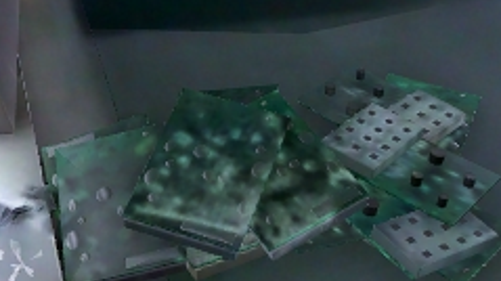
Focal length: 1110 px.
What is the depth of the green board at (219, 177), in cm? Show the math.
Real span ≈ 5.7 cm
Endpoints: (153, 150), (261, 194)
Span in the image = √((261 - 153)² + (194 - 150)²) = 117 px
Depth = focal length × real span / span in the image = 1110 × 5.7 / 117 = 54.1 cm
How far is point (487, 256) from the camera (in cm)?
53.5
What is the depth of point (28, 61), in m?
0.668
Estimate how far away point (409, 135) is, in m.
0.580
